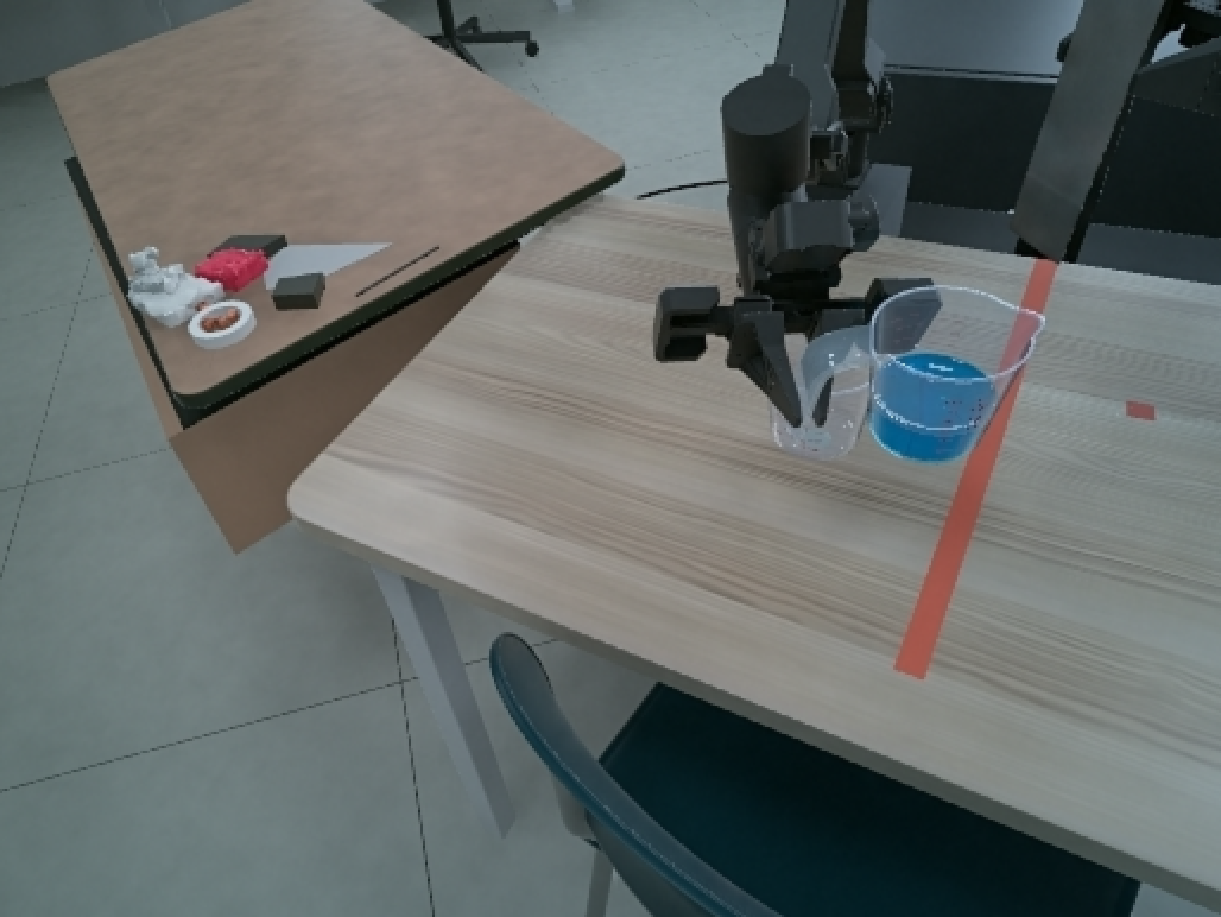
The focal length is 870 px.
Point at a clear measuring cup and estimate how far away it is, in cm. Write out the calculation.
Position in the image: (927, 364)
Edge pixels: (902, 458), (926, 287)
Size in the image = sqrt((926 - 902)**2 + (458 - 287)**2) = 173 px
True size ~ 11.3 cm
Distance = focal length * true size / size in the image = 870 * 11.3 / 173 = 56.8 cm
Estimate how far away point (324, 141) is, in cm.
125.8
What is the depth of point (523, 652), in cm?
63.0
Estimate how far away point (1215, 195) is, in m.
1.266
